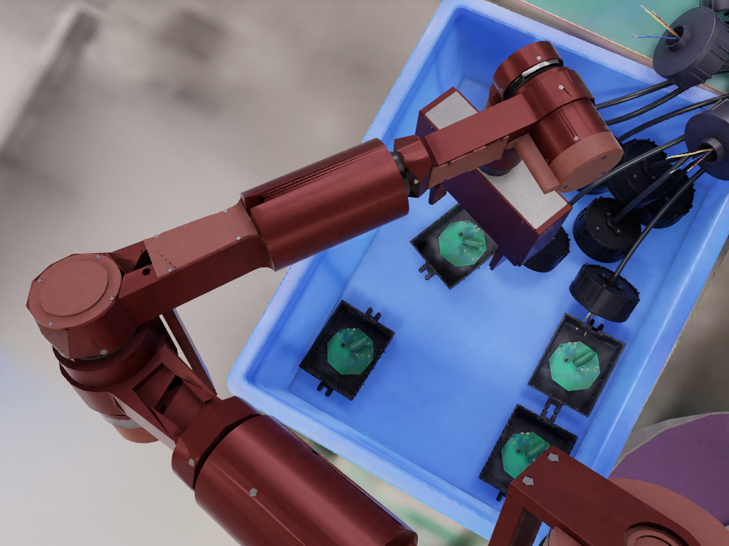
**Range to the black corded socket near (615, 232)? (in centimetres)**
90.5

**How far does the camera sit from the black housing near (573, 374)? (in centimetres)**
91.2

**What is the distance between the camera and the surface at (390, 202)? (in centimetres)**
56.3

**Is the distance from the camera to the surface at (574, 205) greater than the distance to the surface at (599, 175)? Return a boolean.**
true

